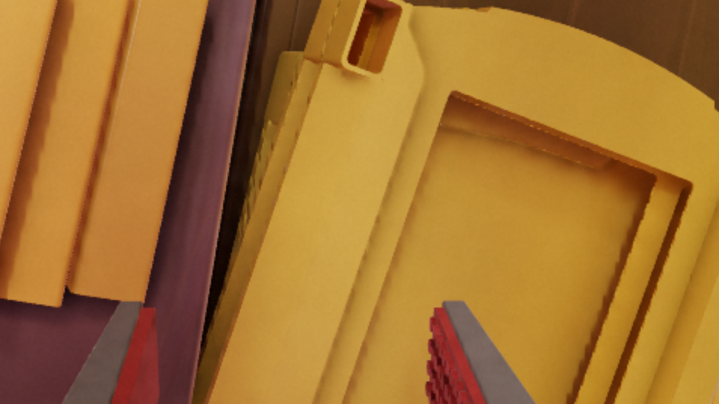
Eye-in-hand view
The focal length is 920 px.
Along the gripper's pointing direction, would the loose yellow post @ (9, 85) lie beyond a 0.098 m advance? True or false? true
Under 0.4 m from my fingertips to the spot at (122, 186)? True or false? true
Where do I need to move, side to side and up and down, to be pointing at the loose yellow post @ (9, 85) in metres? A rough figure will do. left: 0.10 / up: 0.03
